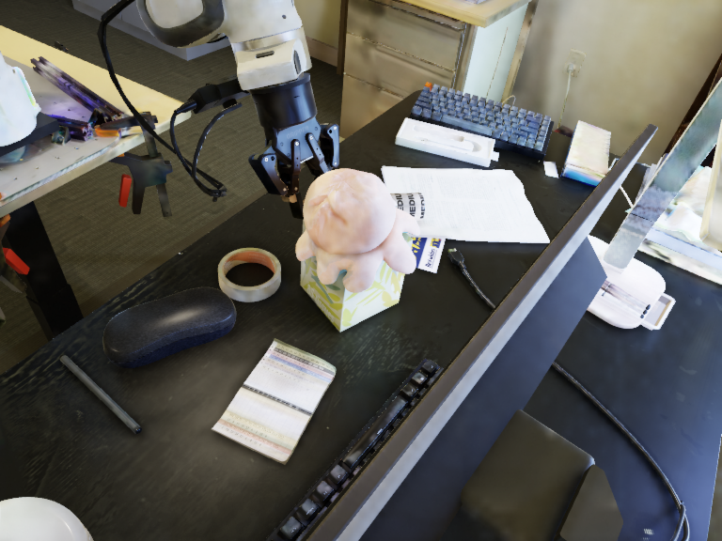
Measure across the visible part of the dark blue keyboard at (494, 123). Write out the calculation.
Actual size ≈ 31.2 cm
Endpoints: (416, 101), (549, 139)
Size in pixels = √((549 - 416)² + (139 - 101)²) = 138 px
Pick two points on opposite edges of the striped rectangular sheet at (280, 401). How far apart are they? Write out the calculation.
Actual size ≈ 9.9 cm
Endpoints: (245, 382), (311, 418)
Size in pixels = √((311 - 245)² + (418 - 382)²) = 75 px
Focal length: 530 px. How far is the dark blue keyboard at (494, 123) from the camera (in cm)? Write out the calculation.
Distance from the camera = focal length · actual size / size in pixels = 530 · 31.2 / 138 = 119.8 cm
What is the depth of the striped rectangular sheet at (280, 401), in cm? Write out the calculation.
Distance from the camera = focal length · actual size / size in pixels = 530 · 9.9 / 75 = 70.0 cm
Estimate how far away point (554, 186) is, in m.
1.094
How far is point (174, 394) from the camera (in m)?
0.660
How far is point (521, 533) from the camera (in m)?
0.327
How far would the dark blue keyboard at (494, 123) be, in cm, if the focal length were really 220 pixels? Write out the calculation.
Distance from the camera = focal length · actual size / size in pixels = 220 · 31.2 / 138 = 49.7 cm
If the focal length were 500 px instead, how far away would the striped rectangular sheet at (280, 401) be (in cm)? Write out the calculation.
Distance from the camera = focal length · actual size / size in pixels = 500 · 9.9 / 75 = 66.0 cm
